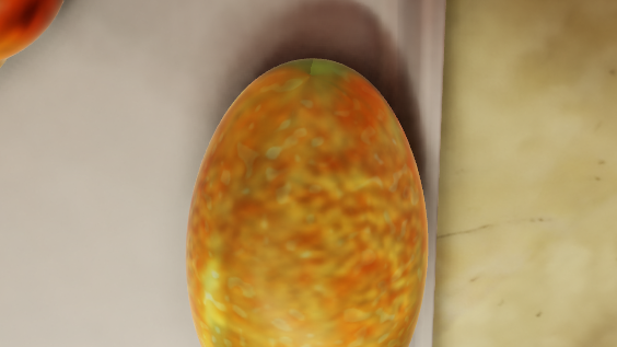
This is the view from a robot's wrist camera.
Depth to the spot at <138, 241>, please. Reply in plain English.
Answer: Looking through the camera, the spot at <138, 241> is about 15.9 centimetres away.
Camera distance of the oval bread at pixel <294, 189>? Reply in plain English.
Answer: Along the camera's viewing axis, the oval bread at pixel <294, 189> is 11.0 centimetres out.
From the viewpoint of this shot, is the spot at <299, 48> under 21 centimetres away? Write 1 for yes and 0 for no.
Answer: 1
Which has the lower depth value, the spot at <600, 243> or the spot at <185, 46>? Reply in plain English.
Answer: The spot at <600, 243> and the spot at <185, 46> differ in depth, and the closer of them is the spot at <185, 46>.
